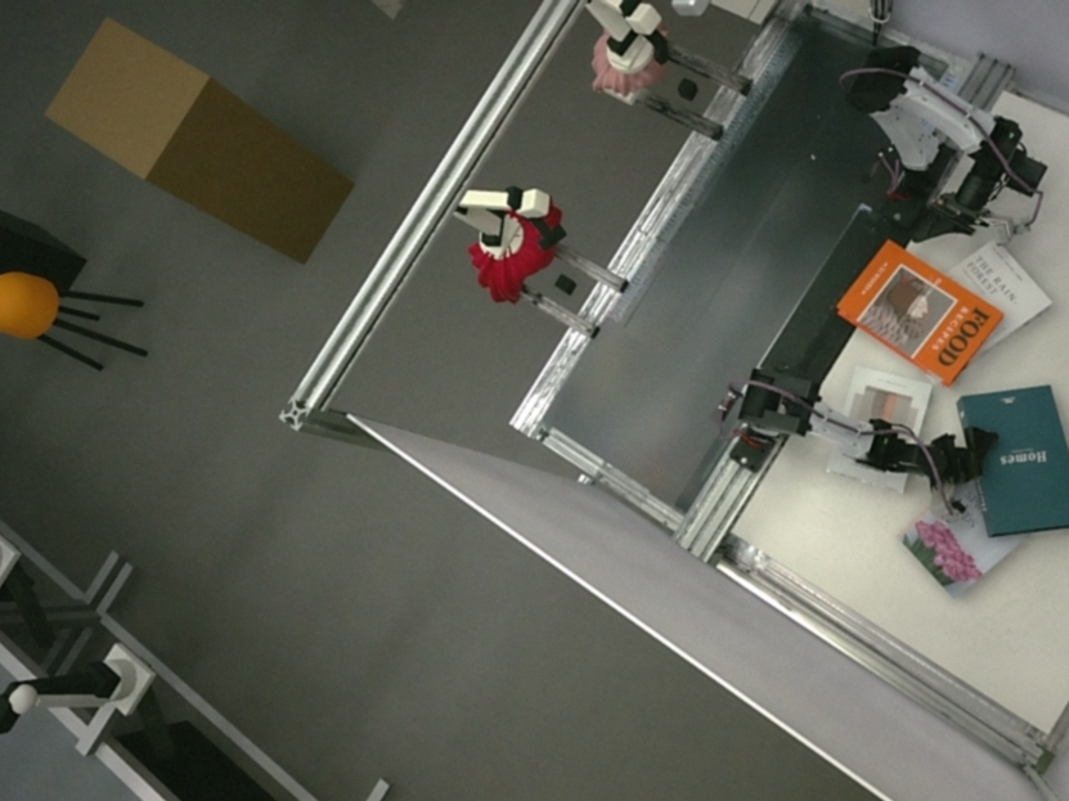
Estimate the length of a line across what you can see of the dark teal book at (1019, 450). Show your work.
True size ≈ 27.8 cm
Edges: (1005, 390), (1038, 532)
Size in pixels = √((1038 - 1005)² + (532 - 390)²) = 146 px
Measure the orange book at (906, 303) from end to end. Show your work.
True size ≈ 27.2 cm
Edges: (861, 273), (976, 350)
Size in pixels = √((976 - 861)² + (350 - 273)²) = 138 px
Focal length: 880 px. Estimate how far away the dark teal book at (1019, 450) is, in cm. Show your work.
Depth = focal length × true size / size in pixels = 880 × 27.8 / 146 = 167.6 cm
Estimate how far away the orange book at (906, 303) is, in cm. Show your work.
Depth = focal length × true size / size in pixels = 880 × 27.2 / 138 = 173.4 cm
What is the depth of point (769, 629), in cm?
146.5
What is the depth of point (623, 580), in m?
1.086
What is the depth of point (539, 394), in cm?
200.4
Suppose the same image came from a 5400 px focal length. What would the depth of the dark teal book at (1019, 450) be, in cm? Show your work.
Depth = focal length × true size / size in pixels = 5400 × 27.8 / 146 = 1028.2 cm
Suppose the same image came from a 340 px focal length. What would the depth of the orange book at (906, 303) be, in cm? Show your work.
Depth = focal length × true size / size in pixels = 340 × 27.2 / 138 = 67.0 cm
